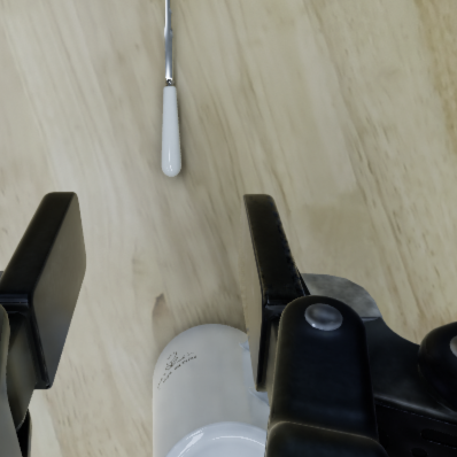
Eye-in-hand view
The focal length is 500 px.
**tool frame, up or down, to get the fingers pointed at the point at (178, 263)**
down

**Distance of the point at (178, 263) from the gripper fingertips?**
23.5 cm

